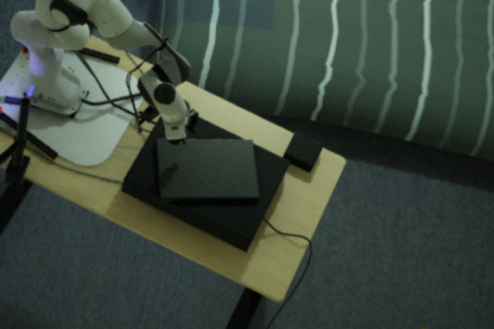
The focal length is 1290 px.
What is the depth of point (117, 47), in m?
3.967
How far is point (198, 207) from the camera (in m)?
4.330
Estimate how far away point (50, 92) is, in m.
4.409
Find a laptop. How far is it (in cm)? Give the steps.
Position in the image: (212, 171)
Edge pixels: (158, 170), (256, 170)
Apparent size = 256 - 158 = 98 px
Actual size: about 34.0 cm
Distance = focal length * actual size / apparent size = 1290 * 34.0 / 98 = 447.6 cm
